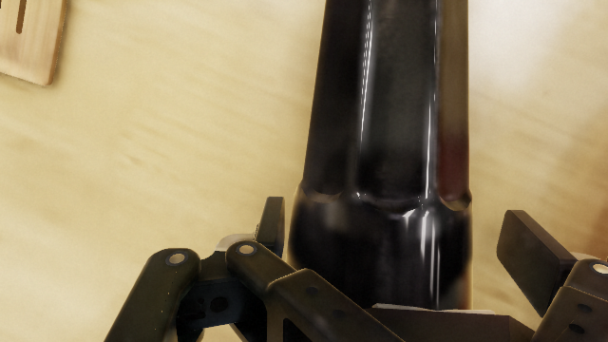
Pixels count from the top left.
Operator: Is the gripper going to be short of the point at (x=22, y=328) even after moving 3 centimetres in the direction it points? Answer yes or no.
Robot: no
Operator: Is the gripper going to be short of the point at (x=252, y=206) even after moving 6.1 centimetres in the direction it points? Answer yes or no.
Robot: no
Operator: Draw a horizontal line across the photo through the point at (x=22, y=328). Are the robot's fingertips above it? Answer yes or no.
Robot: yes
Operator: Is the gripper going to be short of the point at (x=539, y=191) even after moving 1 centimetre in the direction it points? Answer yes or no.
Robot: yes
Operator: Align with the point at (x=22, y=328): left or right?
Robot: left
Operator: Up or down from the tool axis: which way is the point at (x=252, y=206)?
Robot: down
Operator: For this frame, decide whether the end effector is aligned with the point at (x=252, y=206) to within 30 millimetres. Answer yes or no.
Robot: no
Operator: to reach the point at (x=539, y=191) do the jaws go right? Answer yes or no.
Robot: yes
